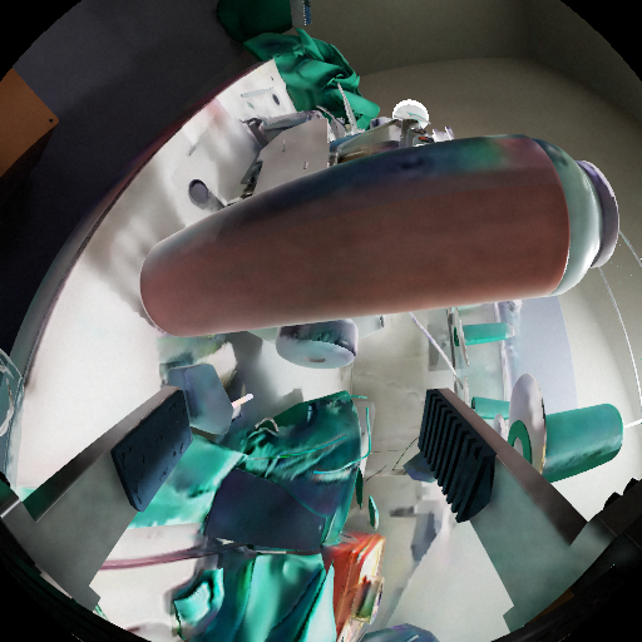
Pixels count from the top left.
Please tell me the depth of the dark flat panel at pixel (282, 517) as seen from the camera.
around 24.2 cm
Given the reddish-brown bottle at pixel (507, 193) and the spot at pixel (188, 287), return the one farther from the camera.
the spot at pixel (188, 287)
Range to the thread stand at pixel (534, 414)?
around 16.2 cm
What distance is the spot at pixel (447, 445) from the camera at?
around 7.1 cm
